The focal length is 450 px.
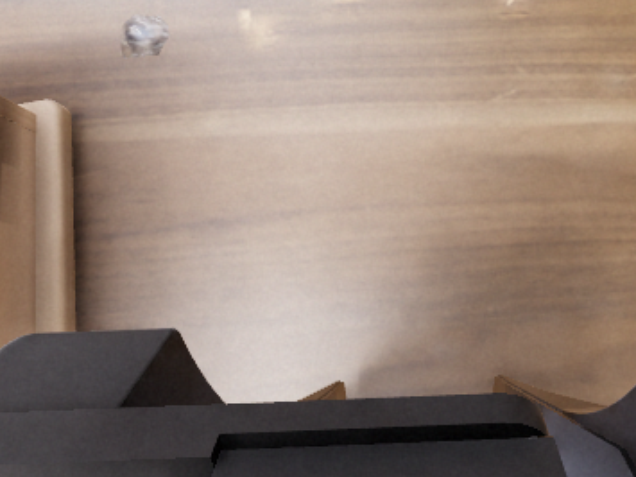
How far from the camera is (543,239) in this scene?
0.164 meters

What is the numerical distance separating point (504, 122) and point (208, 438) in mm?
171

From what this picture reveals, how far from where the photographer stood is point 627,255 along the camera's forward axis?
0.514 feet

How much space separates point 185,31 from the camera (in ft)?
0.683

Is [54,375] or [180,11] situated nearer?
[54,375]

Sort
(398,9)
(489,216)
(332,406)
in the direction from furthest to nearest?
(398,9)
(489,216)
(332,406)

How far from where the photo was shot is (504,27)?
0.591 feet

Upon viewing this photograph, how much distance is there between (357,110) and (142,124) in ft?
0.295

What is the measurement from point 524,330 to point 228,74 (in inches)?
6.35

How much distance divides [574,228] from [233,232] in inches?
5.31

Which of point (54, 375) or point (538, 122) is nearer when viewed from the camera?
point (54, 375)

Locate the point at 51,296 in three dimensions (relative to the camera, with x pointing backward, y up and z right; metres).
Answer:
(-0.188, -0.018, -0.089)

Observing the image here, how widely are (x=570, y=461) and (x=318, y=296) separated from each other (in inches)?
4.22

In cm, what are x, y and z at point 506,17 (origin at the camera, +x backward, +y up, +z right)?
(-18.1, 10.0, 8.6)

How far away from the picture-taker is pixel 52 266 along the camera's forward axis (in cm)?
18.9

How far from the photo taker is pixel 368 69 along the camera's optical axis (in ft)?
0.621

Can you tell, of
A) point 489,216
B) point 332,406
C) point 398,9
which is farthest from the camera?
point 398,9

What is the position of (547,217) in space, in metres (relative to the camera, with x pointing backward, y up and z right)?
(-0.165, 0.008, 0.093)

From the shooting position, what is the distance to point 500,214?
0.554ft

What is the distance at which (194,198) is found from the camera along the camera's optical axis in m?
0.194

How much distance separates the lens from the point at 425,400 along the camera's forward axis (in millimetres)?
42

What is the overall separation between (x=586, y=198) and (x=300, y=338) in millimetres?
125
